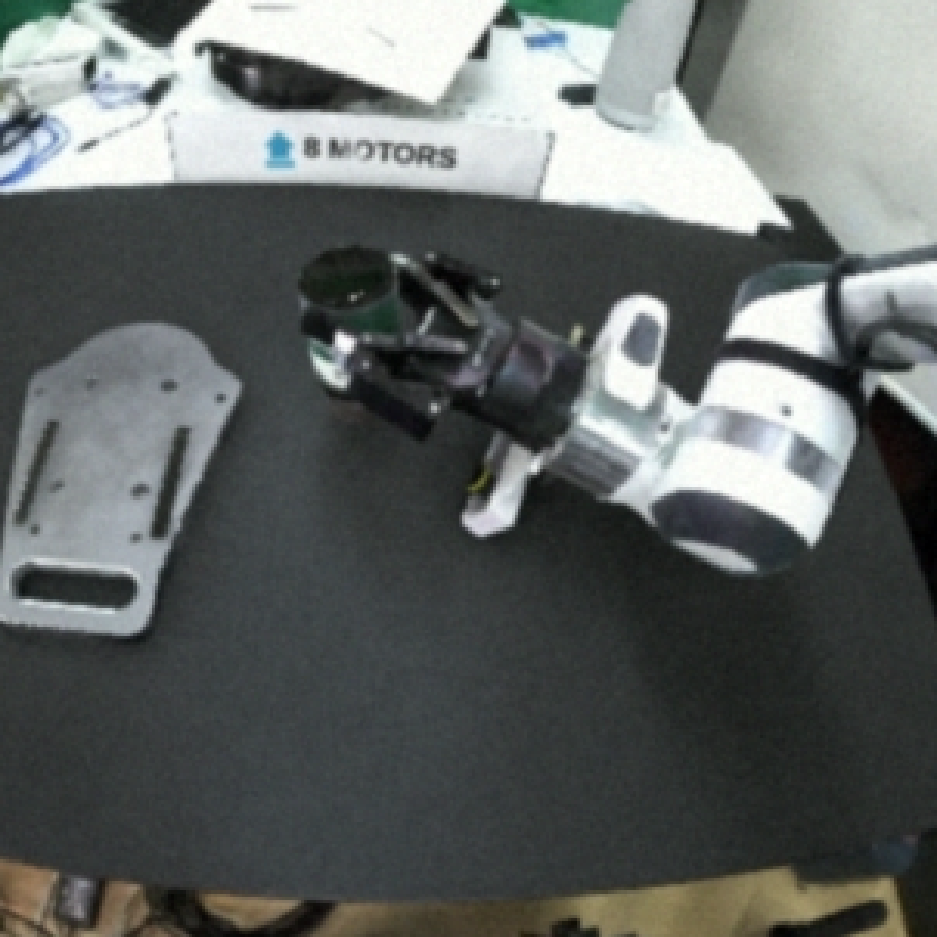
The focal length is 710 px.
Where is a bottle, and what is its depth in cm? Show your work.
Location: (361, 290)
Edges: (298, 290), (397, 290)
Span in the image = 397 − 298 = 99 px
True span ≈ 6.1 cm
Depth = focal length × true span / span in the image = 710 × 6.1 / 99 = 43.7 cm
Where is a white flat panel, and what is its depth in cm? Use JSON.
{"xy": [435, 13], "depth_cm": 65.7}
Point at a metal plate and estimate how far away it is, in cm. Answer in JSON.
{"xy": [94, 417], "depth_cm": 51.8}
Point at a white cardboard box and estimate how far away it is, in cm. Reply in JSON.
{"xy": [221, 141], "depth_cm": 69.8}
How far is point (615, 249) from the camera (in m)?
0.722
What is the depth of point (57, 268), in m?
0.639
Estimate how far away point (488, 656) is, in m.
0.466
